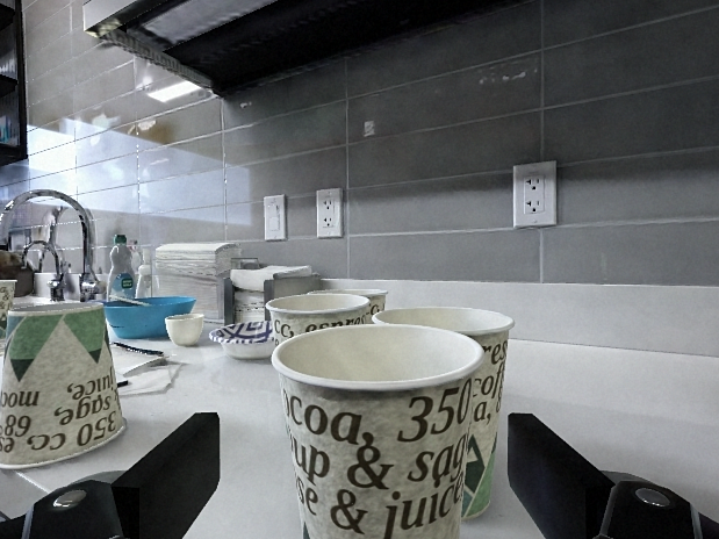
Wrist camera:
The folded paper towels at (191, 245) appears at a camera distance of 92.8 cm.
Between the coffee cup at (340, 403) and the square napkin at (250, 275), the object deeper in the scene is the square napkin.
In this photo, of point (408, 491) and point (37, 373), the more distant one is point (37, 373).
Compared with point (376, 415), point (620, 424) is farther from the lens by 20.3 cm.
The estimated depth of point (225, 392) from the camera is 41.1 cm.
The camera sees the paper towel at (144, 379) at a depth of 45.2 cm.
